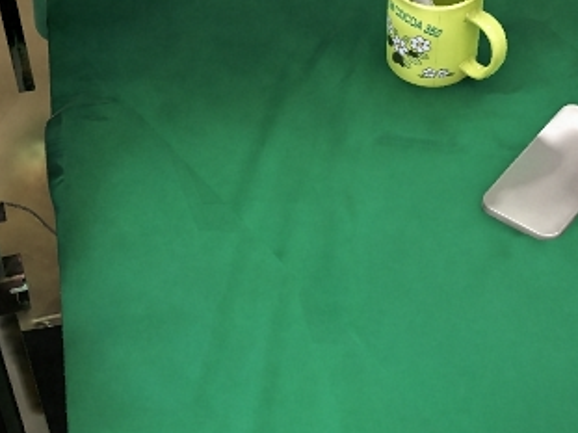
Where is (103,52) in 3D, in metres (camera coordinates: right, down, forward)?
(-0.176, -0.155, 1.310)

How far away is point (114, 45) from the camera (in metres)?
1.317

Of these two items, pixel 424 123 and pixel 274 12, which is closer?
pixel 424 123

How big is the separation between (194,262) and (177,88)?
210mm

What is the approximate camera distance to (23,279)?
102.5cm

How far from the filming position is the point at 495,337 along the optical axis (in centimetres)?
108.1

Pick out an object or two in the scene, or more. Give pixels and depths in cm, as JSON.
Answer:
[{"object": "silver smartphone", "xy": [532, 203], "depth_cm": 116.0}]

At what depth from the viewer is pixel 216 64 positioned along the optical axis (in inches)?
50.95

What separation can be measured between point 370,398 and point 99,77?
0.430 m

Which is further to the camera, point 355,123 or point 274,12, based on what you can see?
point 274,12

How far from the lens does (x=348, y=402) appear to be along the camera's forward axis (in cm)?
104.3

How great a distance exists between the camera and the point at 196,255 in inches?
44.92

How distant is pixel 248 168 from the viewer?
1206 millimetres

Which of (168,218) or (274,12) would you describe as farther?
(274,12)

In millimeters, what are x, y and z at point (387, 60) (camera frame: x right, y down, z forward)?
(91, -145, 1288)

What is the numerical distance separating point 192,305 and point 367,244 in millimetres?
155

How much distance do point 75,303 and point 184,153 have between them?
0.183 m

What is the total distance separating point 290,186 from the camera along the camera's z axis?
119.0 centimetres
